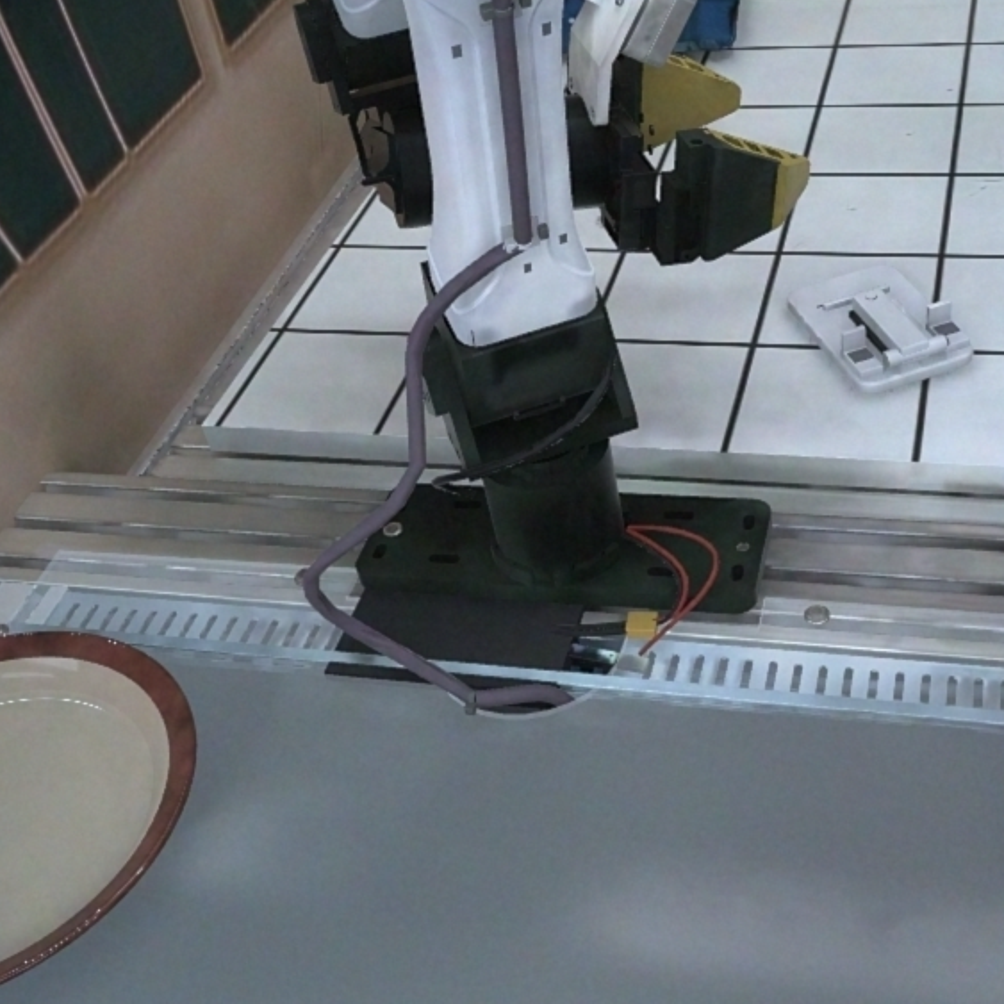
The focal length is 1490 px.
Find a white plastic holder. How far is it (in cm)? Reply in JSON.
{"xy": [865, 311], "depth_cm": 83.6}
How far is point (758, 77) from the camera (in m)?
1.124
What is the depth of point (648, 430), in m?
0.810
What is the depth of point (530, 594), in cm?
71.1
